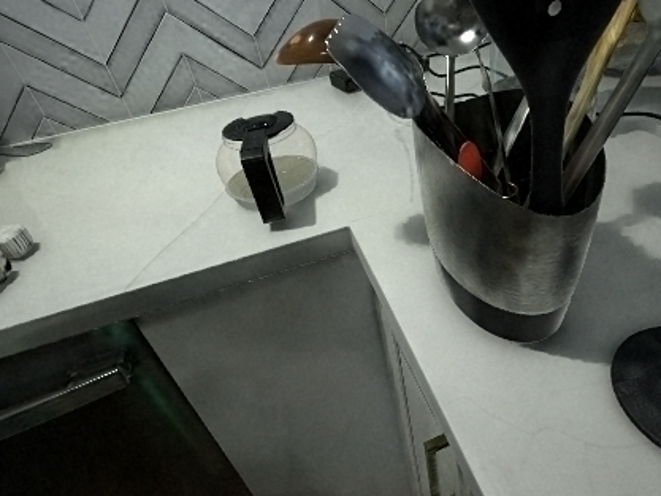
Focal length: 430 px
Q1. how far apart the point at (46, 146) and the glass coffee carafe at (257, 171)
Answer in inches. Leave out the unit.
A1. 27.2

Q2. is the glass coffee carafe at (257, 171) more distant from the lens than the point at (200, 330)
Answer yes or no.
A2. No.

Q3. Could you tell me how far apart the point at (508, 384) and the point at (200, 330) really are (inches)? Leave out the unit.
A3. 15.3

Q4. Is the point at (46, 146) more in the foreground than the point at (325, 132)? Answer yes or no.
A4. No.

